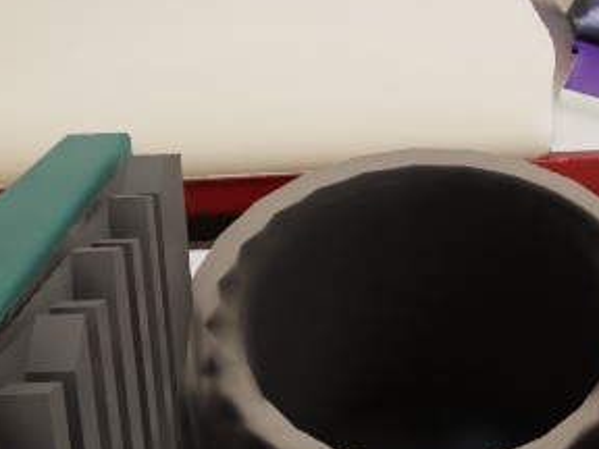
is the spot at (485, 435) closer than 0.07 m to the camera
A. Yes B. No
B

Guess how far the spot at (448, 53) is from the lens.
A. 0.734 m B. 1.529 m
A

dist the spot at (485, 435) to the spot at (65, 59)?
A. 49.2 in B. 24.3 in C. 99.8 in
B

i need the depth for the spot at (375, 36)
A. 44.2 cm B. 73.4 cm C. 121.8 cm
B

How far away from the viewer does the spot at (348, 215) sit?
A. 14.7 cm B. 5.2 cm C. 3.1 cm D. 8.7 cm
D

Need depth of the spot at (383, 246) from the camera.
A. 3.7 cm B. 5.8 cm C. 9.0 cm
C

